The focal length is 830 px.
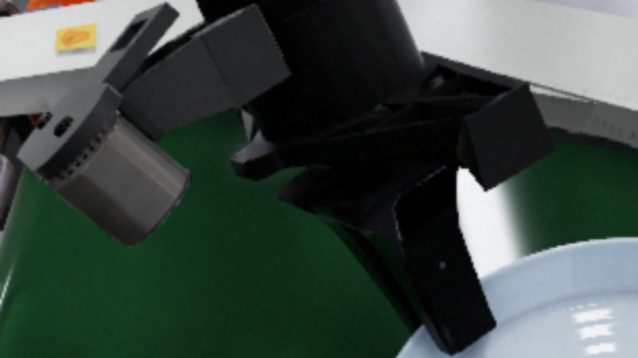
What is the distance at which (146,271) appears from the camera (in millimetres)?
457

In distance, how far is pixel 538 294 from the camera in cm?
30.2

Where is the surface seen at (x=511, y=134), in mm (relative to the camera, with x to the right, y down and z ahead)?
(46, -11, 200)

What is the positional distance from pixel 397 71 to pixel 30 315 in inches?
11.56

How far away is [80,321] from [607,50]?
32.3cm

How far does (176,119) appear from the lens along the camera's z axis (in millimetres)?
224

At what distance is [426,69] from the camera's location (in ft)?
0.836

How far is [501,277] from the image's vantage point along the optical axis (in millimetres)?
298

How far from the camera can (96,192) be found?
0.192m

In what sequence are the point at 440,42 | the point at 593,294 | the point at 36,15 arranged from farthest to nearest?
the point at 36,15 → the point at 440,42 → the point at 593,294

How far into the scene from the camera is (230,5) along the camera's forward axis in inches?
9.36

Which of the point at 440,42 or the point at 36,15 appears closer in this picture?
the point at 440,42

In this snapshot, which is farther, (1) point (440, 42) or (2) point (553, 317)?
(1) point (440, 42)

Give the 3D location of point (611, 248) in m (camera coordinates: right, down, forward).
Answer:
(0.102, 0.025, 0.297)

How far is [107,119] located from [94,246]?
0.294 m

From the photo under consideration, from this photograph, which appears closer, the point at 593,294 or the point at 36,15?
the point at 593,294

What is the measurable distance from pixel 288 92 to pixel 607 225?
252 mm

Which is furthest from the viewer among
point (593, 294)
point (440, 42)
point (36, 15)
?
point (36, 15)

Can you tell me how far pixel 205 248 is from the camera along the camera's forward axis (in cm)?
46.1

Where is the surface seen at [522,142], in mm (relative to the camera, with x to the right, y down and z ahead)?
(48, -9, 201)

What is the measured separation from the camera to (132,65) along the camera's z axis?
8.55 inches

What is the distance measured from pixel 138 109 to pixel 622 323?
7.32 inches

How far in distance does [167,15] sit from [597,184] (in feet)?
0.987
